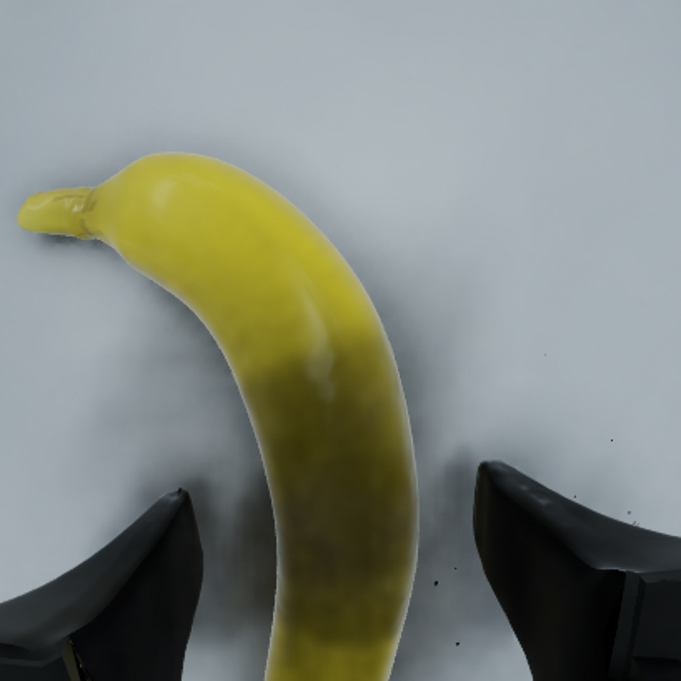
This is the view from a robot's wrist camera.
[INFO] measured distance pixel column 308, row 238 to the yellow banana at column 263, row 245: 10 mm.
[INFO] pixel column 157, row 543 distance from lens: 91 mm.
[INFO] est. distance pixel column 671, row 107 to pixel column 295, row 591: 175 mm.
[INFO] distance camera to pixel column 308, row 238: 106 mm.
[INFO] pixel column 671, row 107 distance to camera: 138 mm.
[INFO] pixel column 295, row 591 distance from lens: 105 mm.
[INFO] true distance pixel column 643, row 228 to pixel column 588, row 212: 19 mm.
[INFO] the yellow banana at column 263, row 245 depth from viewpoint: 101 mm.
